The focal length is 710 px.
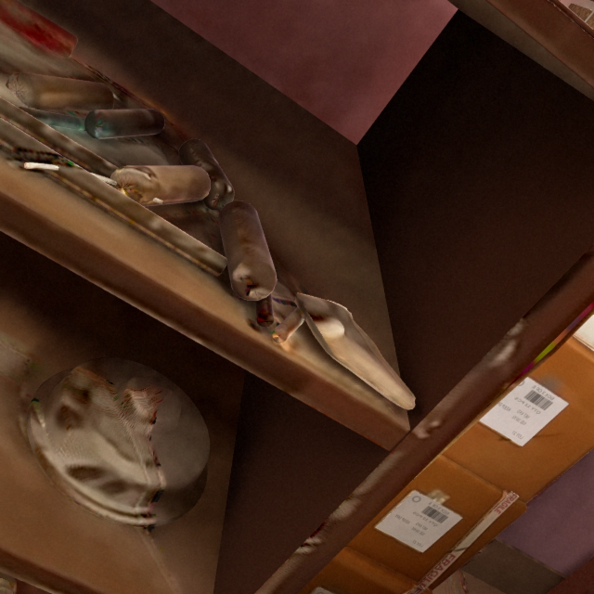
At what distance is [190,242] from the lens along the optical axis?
1.284 ft

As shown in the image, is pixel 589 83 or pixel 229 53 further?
pixel 229 53

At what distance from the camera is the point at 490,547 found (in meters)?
1.243

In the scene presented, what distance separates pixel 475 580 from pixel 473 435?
0.654 m

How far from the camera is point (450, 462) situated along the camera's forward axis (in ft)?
2.494

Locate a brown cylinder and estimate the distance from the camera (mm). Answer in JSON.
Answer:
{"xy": [236, 235], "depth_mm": 410}

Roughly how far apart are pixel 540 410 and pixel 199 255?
1.556 ft

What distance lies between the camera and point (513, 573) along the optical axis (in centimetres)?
127.3

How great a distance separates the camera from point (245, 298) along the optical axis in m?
0.392

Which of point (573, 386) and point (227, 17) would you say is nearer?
point (573, 386)

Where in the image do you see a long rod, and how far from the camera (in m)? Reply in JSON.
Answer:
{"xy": [26, 150], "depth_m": 0.367}

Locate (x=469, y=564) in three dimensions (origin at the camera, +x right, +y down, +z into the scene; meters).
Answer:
(0.307, 0.477, 1.265)

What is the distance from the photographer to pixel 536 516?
1219mm

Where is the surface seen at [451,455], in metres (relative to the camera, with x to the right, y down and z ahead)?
(0.165, 0.169, 0.759)

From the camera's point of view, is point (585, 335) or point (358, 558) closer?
point (585, 335)

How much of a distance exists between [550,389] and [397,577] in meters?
0.295

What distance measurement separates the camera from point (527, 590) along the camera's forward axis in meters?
1.294

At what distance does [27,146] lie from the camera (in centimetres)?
36.7

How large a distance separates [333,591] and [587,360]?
0.399m
